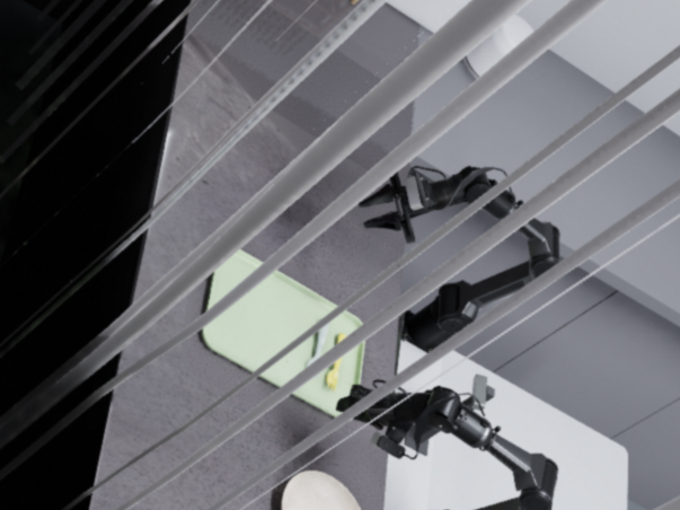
range to point (67, 104): 451 cm
point (644, 458) depth (from camera): 529 cm
distance camera to point (84, 121): 433 cm
viewer distance to point (296, 500): 348 cm
depth at point (335, 480): 354 cm
point (656, 342) depth from viewpoint: 489 cm
true distance point (296, 500) to point (644, 458): 205 cm
3D distance between point (67, 104) and point (584, 227): 130 cm
